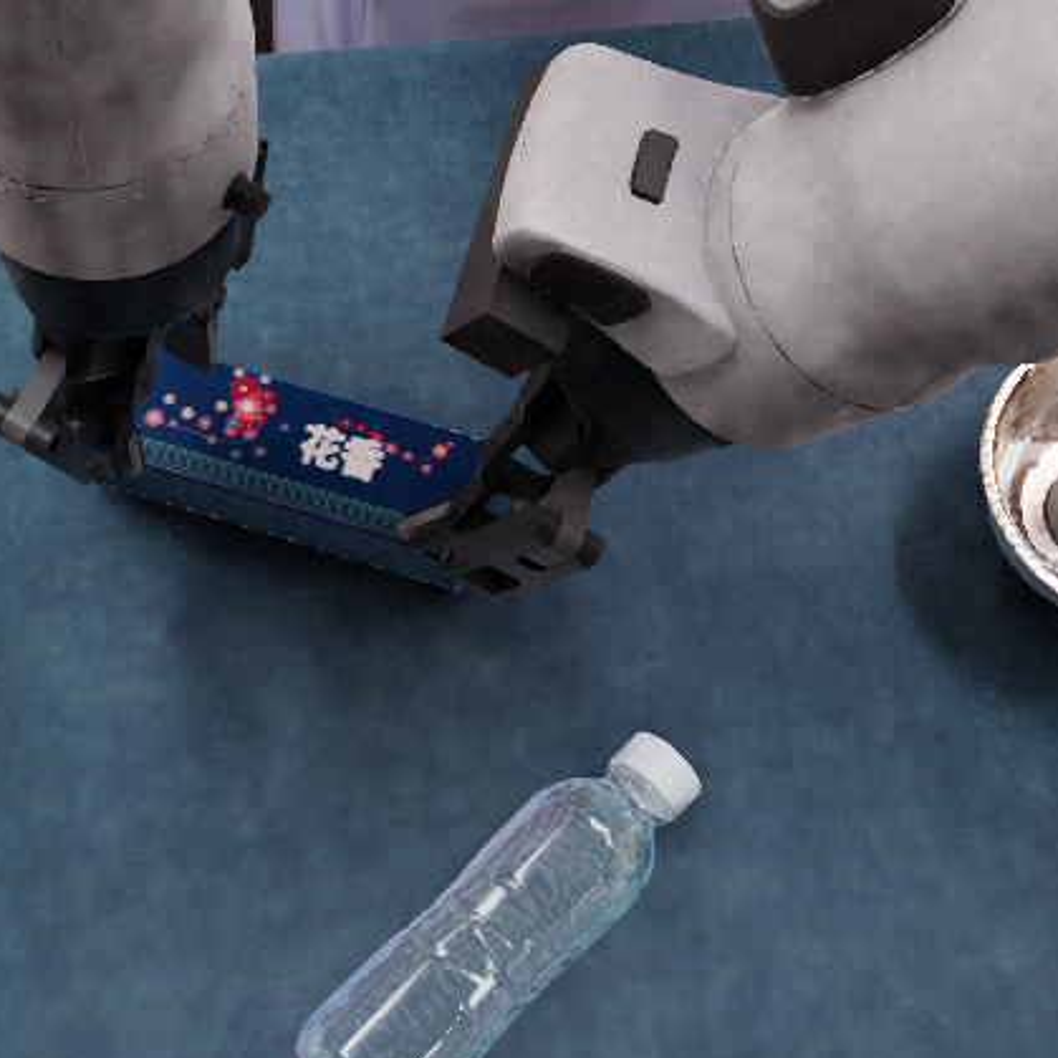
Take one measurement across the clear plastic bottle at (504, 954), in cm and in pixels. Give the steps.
Actual size ≈ 4.8 cm
Endpoints: (443, 893), (540, 990)
Apparent size = √((540 − 443)² + (990 − 893)²) = 137 px
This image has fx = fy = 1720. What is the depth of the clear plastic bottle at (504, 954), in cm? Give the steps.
Depth = focal length × actual size ÷ apparent size = 1720 × 4.8 ÷ 137 = 60.3 cm
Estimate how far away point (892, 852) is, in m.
0.667
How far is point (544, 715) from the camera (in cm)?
68.6
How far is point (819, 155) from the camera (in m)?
0.416
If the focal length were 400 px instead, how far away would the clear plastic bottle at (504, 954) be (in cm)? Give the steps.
Depth = focal length × actual size ÷ apparent size = 400 × 4.8 ÷ 137 = 14.0 cm
